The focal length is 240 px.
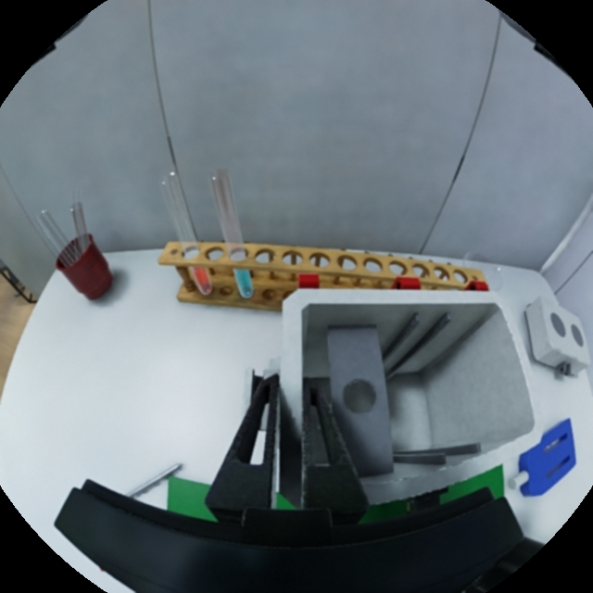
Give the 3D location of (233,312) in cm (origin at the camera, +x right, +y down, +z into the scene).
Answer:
(-8.3, 2.1, 31.1)

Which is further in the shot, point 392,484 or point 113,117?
point 113,117

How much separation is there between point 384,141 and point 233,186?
0.213 m

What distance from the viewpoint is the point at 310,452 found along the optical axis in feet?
0.210

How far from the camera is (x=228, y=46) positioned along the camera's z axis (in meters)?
0.154

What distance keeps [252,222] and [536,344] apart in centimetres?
51.6

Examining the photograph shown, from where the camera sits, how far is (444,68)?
14.9 centimetres

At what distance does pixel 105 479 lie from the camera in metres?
0.163

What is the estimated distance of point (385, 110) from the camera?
0.212 metres

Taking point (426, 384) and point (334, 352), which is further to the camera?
point (426, 384)

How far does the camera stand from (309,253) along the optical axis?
0.844 feet

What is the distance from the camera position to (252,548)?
0.088 ft

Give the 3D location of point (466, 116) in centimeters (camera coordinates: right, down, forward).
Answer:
(21.5, -22.8, 19.1)

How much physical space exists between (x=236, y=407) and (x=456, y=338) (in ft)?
0.749

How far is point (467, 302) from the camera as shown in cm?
13.1

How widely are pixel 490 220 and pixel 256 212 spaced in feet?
1.332

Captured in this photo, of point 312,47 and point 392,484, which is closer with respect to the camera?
point 392,484
